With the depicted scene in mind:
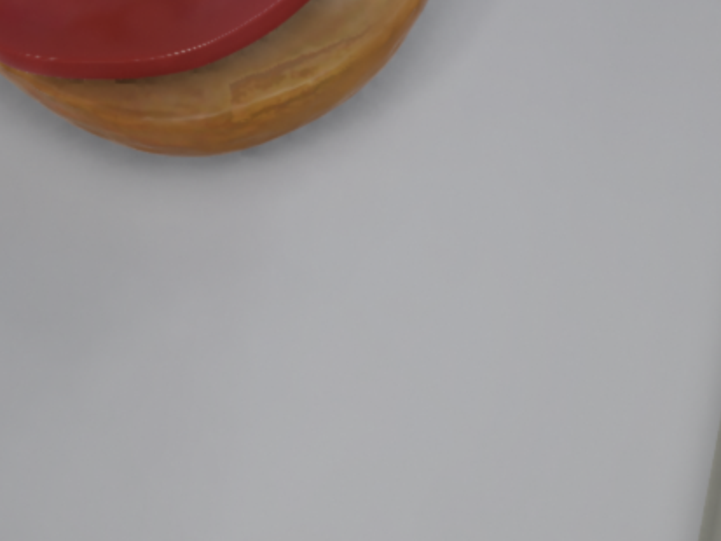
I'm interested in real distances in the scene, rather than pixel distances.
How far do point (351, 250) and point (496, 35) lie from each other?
5.3 cm

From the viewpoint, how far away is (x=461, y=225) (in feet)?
0.520

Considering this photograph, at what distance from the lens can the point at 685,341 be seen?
0.157 metres

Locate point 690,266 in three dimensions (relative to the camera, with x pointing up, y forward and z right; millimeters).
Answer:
(1, 160, 62)

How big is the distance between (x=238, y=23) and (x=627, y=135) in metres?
0.079

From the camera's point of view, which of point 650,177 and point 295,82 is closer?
point 295,82

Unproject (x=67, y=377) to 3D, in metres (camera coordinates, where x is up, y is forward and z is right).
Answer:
(-0.019, 0.147, -0.052)

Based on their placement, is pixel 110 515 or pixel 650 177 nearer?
pixel 110 515

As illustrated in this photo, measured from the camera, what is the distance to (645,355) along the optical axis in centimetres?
15.6

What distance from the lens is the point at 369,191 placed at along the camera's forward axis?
0.520 ft

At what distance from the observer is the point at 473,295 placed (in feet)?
0.511

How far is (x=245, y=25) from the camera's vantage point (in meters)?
0.135

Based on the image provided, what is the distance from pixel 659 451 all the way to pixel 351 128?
0.082 m

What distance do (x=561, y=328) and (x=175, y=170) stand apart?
7.8 centimetres

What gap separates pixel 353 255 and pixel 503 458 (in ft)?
0.148

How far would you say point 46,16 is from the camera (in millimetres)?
134

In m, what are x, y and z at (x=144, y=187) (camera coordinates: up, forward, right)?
(0.016, 0.156, -0.041)

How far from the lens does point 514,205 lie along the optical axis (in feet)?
0.525

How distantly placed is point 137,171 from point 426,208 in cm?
5.5

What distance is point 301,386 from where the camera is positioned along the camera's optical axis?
0.492 feet
